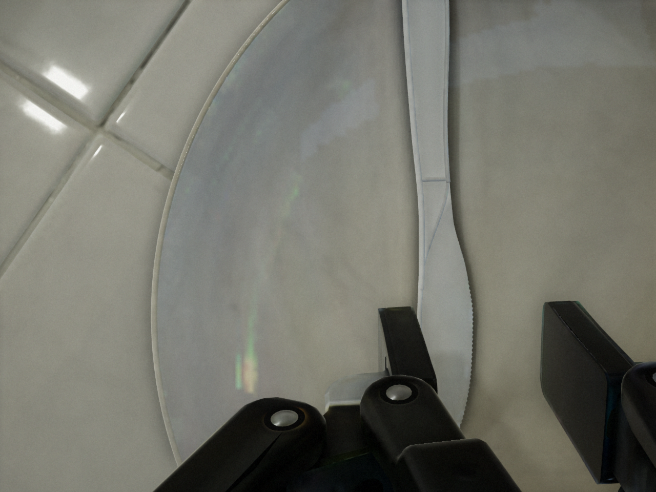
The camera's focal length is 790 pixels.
distance from camera to the white utensil near (x=440, y=329): 21 cm
camera proximity the spot at pixel (x=169, y=221) vs the spot at pixel (x=222, y=22): the spot at pixel (x=169, y=221)
d(the white utensil near (x=440, y=329), the spot at pixel (x=275, y=72)): 8 cm
